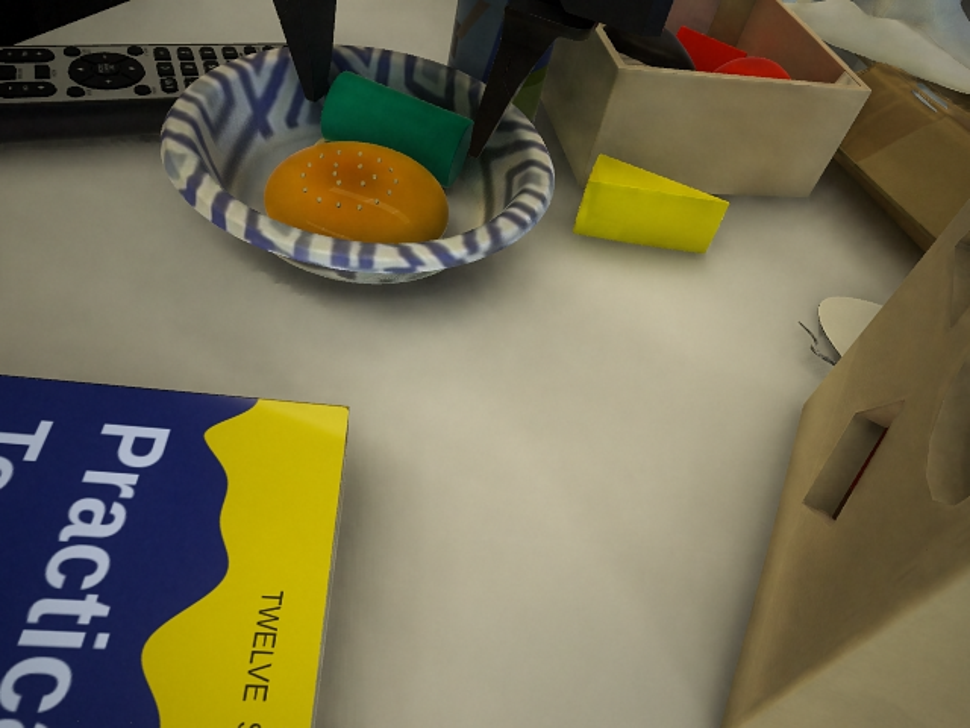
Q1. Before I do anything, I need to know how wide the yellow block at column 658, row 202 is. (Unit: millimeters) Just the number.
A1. 31

